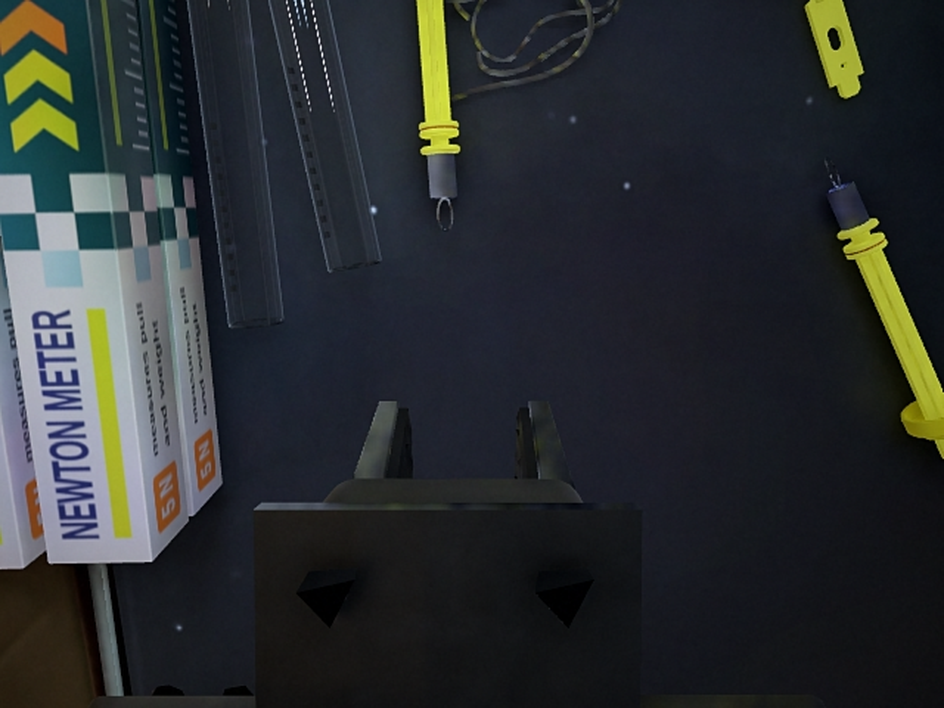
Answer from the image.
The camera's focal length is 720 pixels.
- L/R of the yellow rod at x=915, y=357 w.r.t. gripper: right
- the clear plastic tube at x=323, y=137 from fingertips, gripper axes (m; use signs: + is right and down and forward): (-0.046, -0.047, 0.110)
- L/R offset from the jaws to the yellow slotted bar at x=825, y=11 (m; use signs: + is right): 0.118
- left/right shift for the surface at x=186, y=160 (m; use signs: + is right): -0.096
- Euclidean distance to the surface at x=137, y=278 from fingertips (m): 0.121
- offset from gripper axis to the surface at x=151, y=106 (m; count right and down as positive): (-0.096, -0.057)
- Tool tip up/down in camera frame to the yellow slotted bar at x=825, y=11: up
- fingertips to the yellow rod at x=915, y=357 along approach axis (m): 0.098
